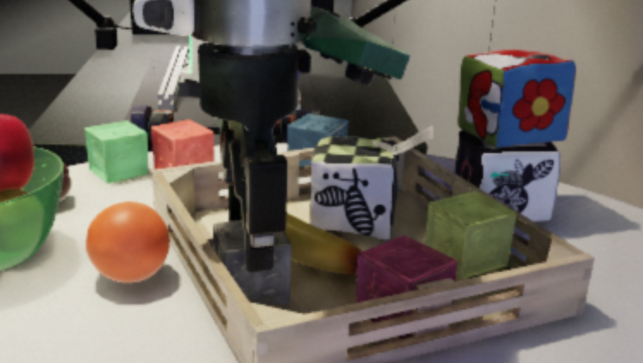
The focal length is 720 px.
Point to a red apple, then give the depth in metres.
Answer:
(9, 147), 0.621 metres

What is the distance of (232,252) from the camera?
21.92 inches

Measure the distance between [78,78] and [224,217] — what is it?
74.7cm

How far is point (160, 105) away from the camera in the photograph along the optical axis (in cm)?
113.1

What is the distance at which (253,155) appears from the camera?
0.517 metres

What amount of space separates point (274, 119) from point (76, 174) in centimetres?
40.5

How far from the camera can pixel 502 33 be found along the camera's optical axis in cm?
224.4

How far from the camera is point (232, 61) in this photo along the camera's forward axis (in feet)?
1.620

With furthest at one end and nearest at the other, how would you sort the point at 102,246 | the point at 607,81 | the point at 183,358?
1. the point at 607,81
2. the point at 102,246
3. the point at 183,358

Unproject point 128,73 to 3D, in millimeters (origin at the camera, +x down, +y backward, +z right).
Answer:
(-212, -1387, -378)

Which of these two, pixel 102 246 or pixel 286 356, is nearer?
pixel 286 356

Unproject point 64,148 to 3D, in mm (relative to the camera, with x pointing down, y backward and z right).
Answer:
(-48, -1028, -376)

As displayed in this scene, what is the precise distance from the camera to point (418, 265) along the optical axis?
0.556 meters

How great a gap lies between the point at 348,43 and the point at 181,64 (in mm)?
845

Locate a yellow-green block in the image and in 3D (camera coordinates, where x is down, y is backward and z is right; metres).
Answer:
[483, 239], at (0.050, -0.638, 0.139)

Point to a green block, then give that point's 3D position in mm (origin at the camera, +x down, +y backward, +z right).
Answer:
[128, 152], at (-34, -813, -222)

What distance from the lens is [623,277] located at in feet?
2.164

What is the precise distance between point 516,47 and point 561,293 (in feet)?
5.462

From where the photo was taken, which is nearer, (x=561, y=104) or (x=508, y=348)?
(x=508, y=348)

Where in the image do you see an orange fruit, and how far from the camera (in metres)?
(133, 255), 0.578 metres

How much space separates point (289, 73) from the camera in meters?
0.515
